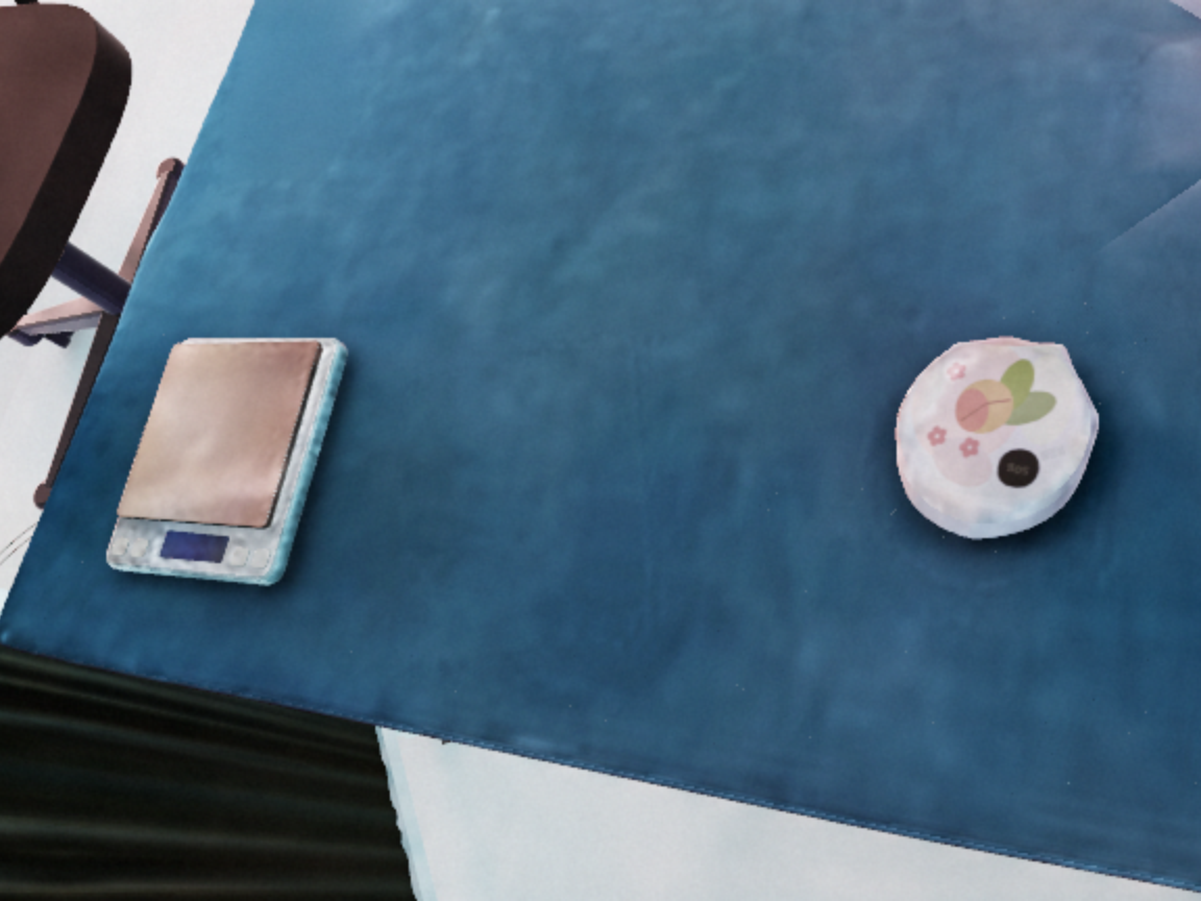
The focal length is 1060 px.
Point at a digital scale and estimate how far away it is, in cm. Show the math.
Position in the image: (234, 461)
Endpoints: (190, 577), (260, 338)
Span in the image = √((260 − 190)² + (577 − 338)²) = 249 px
Real span ≈ 12.3 cm
Depth = focal length × real span / span in the image = 1060 × 12.3 / 249 = 52.4 cm
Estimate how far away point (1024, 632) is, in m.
0.38
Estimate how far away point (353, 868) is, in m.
1.01
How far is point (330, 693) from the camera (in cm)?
46.5
